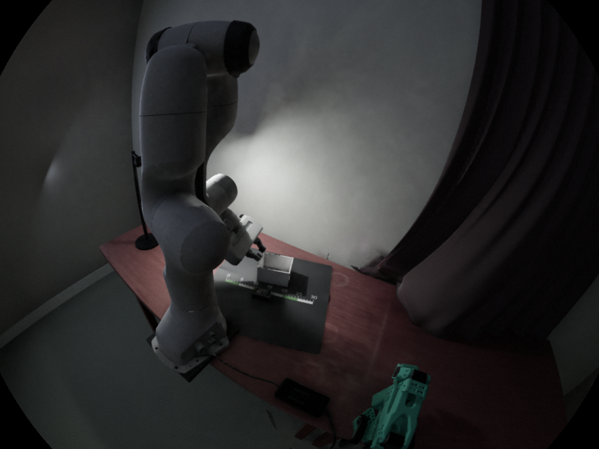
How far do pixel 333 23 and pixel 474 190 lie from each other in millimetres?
707

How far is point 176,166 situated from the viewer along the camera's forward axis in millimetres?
293

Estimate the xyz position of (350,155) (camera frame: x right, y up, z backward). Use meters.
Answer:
(0.171, 0.230, -0.735)

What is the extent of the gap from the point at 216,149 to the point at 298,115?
0.46 metres

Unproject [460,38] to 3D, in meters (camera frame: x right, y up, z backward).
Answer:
(0.478, 0.553, -0.404)

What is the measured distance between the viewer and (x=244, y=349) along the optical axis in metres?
0.53

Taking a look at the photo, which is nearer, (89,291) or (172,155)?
(172,155)

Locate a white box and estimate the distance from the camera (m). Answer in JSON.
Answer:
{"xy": [280, 268], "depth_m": 0.822}

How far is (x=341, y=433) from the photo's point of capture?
352mm

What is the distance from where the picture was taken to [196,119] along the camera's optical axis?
0.927 feet

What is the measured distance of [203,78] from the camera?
0.27m

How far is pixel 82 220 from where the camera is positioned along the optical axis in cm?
116.8

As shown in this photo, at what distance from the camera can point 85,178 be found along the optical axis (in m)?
1.11

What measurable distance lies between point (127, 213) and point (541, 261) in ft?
8.12

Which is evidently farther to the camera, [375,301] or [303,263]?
[303,263]

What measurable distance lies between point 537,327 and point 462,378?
1.825 feet

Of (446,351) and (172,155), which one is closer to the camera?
(172,155)

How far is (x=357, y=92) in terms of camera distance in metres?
0.64
